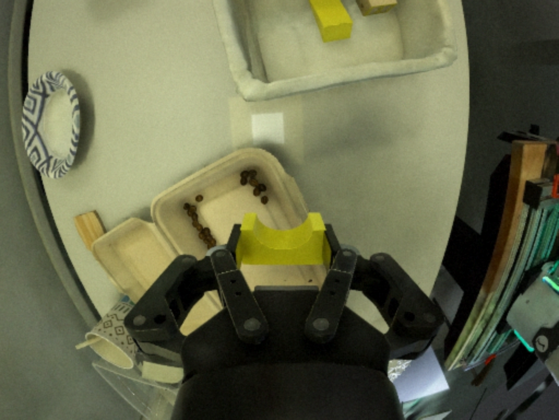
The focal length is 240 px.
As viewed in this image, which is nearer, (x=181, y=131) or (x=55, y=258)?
(x=181, y=131)

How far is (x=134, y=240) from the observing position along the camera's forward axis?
0.304 meters

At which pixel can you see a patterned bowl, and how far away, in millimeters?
(54, 150), 249 millimeters

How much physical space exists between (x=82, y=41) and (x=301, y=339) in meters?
0.405

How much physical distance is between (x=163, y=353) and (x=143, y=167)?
24.6 centimetres

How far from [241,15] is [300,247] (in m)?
0.201

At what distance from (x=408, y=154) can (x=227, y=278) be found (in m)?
0.246

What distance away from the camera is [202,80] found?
0.741 ft

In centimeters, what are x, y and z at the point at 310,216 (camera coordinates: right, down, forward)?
(2.4, 0.5, 18.4)

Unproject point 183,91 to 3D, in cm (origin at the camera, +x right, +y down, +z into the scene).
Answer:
(-10.5, -13.0, 23.0)

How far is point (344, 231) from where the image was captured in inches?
11.54

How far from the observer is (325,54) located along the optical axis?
205mm

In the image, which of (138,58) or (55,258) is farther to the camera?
(55,258)

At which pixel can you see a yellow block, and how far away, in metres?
(339, 27), 0.178 metres

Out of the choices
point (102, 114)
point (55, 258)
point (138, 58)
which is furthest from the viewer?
point (55, 258)

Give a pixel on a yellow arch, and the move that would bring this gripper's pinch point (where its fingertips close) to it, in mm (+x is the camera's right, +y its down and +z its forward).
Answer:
(254, 242), offset (-20, 5, -15)

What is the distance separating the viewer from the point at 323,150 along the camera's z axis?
0.834 ft

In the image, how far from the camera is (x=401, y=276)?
0.362ft

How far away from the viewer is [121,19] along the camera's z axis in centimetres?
18.7

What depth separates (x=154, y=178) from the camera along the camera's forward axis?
0.272m
